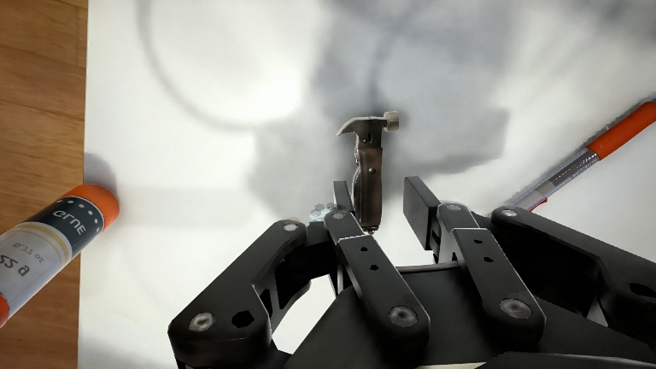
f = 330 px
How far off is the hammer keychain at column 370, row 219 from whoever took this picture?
The distance between the lens and the hammer keychain at column 370, row 219 is 19.0 cm.
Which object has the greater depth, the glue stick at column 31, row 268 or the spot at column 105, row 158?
Ranking the glue stick at column 31, row 268 and the spot at column 105, row 158 by depth, the farther comes out as the spot at column 105, row 158.
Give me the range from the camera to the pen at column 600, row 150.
The range from the camera to the pen at column 600, row 150 is 18.6 cm.
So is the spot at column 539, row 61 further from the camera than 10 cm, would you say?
yes
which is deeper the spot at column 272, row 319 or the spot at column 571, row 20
Seen from the camera, of the spot at column 272, row 319 and the spot at column 571, row 20 the further one is the spot at column 571, row 20.
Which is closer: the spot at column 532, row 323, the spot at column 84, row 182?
Between the spot at column 532, row 323 and the spot at column 84, row 182, the lens is nearest to the spot at column 532, row 323.
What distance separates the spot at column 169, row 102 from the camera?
The range from the camera to the spot at column 169, row 102 is 17.0 cm.
